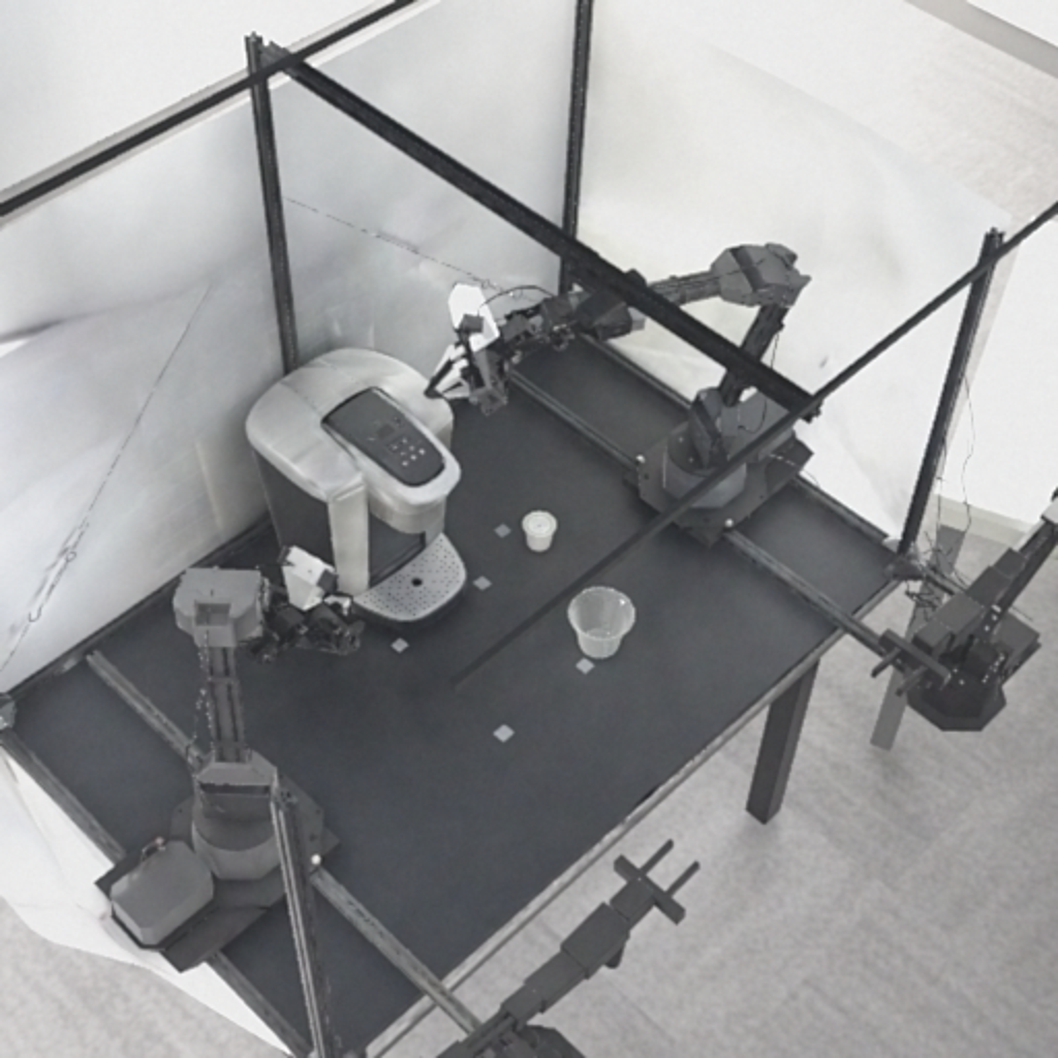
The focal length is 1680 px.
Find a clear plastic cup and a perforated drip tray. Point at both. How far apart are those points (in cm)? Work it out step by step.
Clear plastic cup: at (592, 610), depth ≈ 250.4 cm
Perforated drip tray: at (430, 583), depth ≈ 253.6 cm
Difference across the image ≈ 24.5 cm
Depth difference = 253.6 − 250.4 = 3.2 cm
Total distance = √(difference across the image² + depth difference²) = √(24.5² + 3.2²) = 24.7 cm
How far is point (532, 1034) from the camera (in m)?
1.963
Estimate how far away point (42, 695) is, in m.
2.427
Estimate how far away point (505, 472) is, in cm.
273.0
